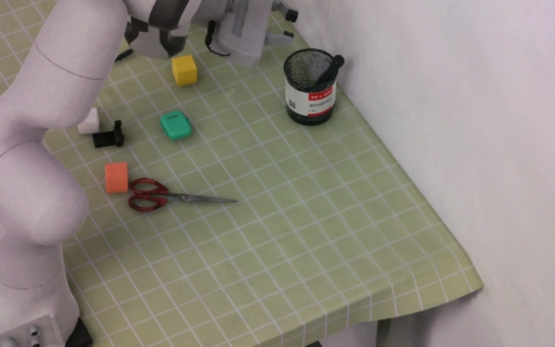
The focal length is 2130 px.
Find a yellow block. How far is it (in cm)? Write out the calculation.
Location: (183, 68)
Edges: (181, 56), (187, 84)
Apparent span = √((187 - 181)² + (84 - 56)²) = 29 px
Actual span ≈ 4.8 cm
Depth = focal length · actual span / apparent span = 2130 · 4.8 / 29 = 352.6 cm
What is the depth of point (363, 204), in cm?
341.9
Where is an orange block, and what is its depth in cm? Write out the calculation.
Location: (120, 177)
Edges: (115, 162), (117, 192)
Apparent span = √((117 - 115)² + (192 - 162)²) = 30 px
Actual span ≈ 4.7 cm
Depth = focal length · actual span / apparent span = 2130 · 4.7 / 30 = 333.7 cm
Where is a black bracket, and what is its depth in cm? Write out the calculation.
Location: (114, 137)
Edges: (93, 138), (122, 132)
Apparent span = √((122 - 93)² + (138 - 132)²) = 30 px
Actual span ≈ 4.9 cm
Depth = focal length · actual span / apparent span = 2130 · 4.9 / 30 = 347.9 cm
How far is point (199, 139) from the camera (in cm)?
350.4
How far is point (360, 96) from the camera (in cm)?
352.2
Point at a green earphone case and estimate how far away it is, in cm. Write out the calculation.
Location: (176, 124)
Edges: (163, 129), (189, 121)
Apparent span = √((189 - 163)² + (129 - 121)²) = 27 px
Actual span ≈ 4.5 cm
Depth = focal length · actual span / apparent span = 2130 · 4.5 / 27 = 355.0 cm
